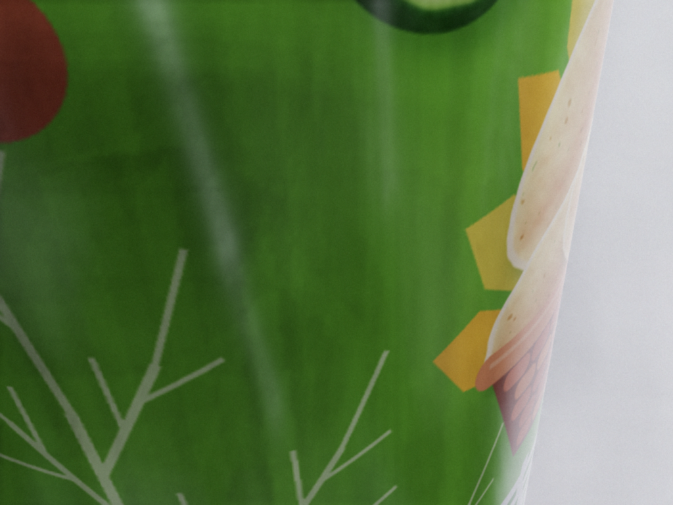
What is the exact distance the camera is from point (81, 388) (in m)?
0.035

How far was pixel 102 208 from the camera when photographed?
0.030m

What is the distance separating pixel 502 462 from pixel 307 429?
0.074 ft

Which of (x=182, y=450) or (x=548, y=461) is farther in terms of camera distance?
(x=548, y=461)

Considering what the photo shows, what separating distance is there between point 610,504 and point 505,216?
16.1 centimetres

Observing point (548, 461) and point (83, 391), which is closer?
point (83, 391)

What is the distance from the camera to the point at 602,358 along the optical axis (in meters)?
0.151

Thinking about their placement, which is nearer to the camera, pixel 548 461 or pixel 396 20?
pixel 396 20

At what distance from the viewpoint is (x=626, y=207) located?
0.134 m

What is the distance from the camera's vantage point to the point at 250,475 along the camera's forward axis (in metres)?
0.040

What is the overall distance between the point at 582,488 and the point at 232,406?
6.23 inches

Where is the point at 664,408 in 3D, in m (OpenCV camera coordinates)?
(0.078, 0.037, 0.158)

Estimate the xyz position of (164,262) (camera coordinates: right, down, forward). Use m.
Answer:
(-0.008, 0.000, 0.031)

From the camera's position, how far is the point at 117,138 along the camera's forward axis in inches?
1.10

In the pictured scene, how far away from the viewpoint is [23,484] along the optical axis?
4.1 centimetres

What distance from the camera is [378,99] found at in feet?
0.099

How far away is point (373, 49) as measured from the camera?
0.029m

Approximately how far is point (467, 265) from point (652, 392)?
138mm

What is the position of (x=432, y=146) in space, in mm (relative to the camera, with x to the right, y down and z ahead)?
(5, -5, 33)

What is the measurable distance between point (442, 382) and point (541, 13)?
0.022 meters

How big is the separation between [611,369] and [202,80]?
0.482 ft
